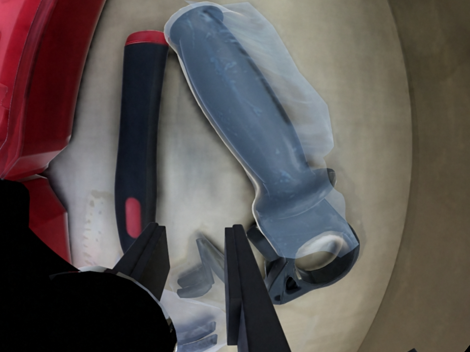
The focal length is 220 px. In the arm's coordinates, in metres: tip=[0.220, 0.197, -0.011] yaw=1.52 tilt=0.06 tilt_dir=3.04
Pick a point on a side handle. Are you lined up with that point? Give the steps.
Side handle: at (240, 76)
Where the gripper would land: (201, 218)
Gap right in the image ≈ 0.018 m
Gap up in the image ≈ 0.071 m
Image right, in the arm's axes = (cos(yaw), sin(yaw)) = (cos(1.52), sin(1.52)) = (0.051, 0.999)
Image up, in the arm's axes = (-sin(yaw), cos(yaw)) = (-0.999, 0.051)
Move = gap right · image right + gap up · image up = 0.018 · (0.051, 0.999) + 0.071 · (-0.999, 0.051) = (-0.070, 0.022) m
Goal = tip + move = (0.220, 0.197) + (-0.070, 0.022) = (0.150, 0.219) m
Length of the move = √((-0.070)² + 0.022²) = 0.073 m
Lined up (within 0.02 m)? 0.073 ≥ 0.02, so no
